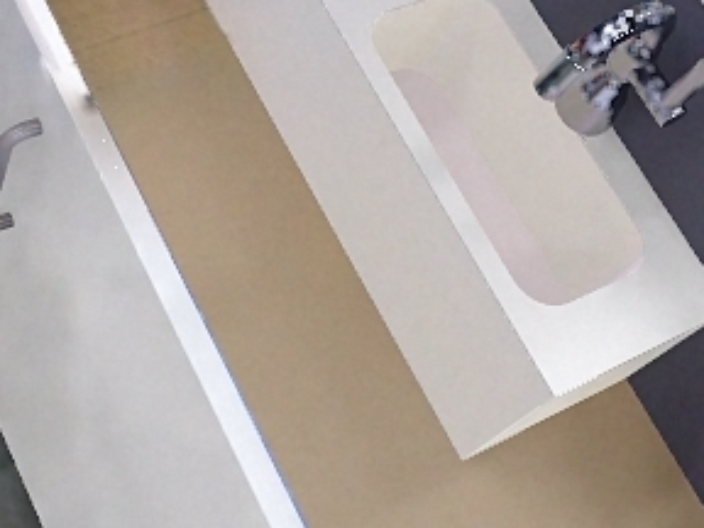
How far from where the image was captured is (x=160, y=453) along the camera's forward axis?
2.414 feet

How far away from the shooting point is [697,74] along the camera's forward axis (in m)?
0.579

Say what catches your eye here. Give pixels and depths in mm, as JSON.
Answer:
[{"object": "white panel", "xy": [91, 453], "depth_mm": 844}]

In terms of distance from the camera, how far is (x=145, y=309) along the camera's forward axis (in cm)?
68.5

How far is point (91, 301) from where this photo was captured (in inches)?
29.63

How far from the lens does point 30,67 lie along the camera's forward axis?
2.347 ft
